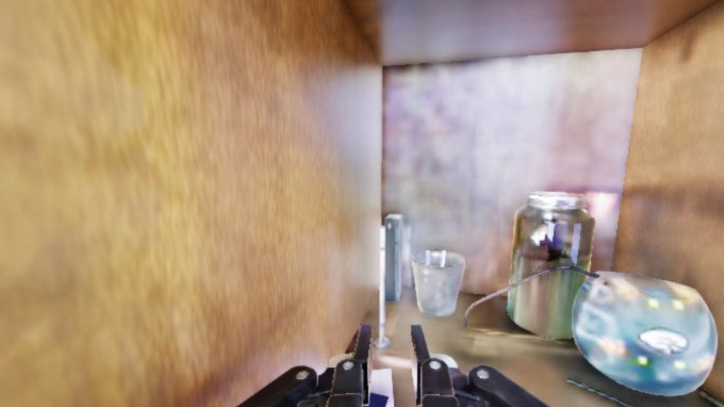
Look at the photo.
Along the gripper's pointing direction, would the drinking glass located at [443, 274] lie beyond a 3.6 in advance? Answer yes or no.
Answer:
yes
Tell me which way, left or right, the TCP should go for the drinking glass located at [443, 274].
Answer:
right
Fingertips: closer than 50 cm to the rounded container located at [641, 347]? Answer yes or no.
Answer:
yes
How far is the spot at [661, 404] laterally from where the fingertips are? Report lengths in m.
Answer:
0.23 m right
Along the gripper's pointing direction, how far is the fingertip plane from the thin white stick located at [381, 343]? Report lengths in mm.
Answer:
134 mm
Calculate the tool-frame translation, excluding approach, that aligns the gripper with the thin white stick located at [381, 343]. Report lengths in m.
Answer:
0.01 m left / 0.08 m down
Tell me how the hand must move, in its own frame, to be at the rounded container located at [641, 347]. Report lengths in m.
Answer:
0.21 m right / 0.04 m down / 0.06 m forward
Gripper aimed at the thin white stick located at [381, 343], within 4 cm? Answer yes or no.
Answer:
no
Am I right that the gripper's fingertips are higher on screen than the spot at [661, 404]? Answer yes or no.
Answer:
yes
